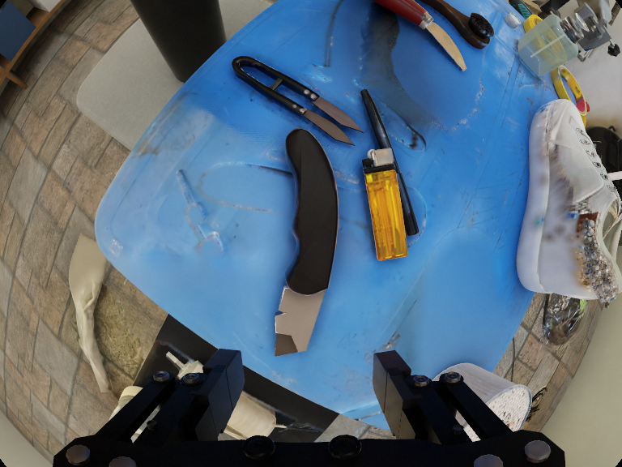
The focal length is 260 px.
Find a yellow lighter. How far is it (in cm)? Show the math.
Pixel: (380, 162)
Edges: (376, 150), (393, 258)
Apparent span = √((393 - 376)² + (258 - 150)²) = 109 px
Physical span ≈ 8.1 cm
Depth = focal length · physical span / apparent span = 260 · 8.1 / 109 = 19.3 cm
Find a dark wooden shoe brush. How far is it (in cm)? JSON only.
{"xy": [481, 33], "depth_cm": 19.7}
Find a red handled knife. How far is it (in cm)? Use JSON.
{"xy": [417, 17], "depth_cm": 19.2}
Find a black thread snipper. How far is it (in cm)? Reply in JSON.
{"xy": [308, 96], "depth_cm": 18.5}
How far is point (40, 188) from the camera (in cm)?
62.9
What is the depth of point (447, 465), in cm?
2.7
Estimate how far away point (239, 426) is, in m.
0.315
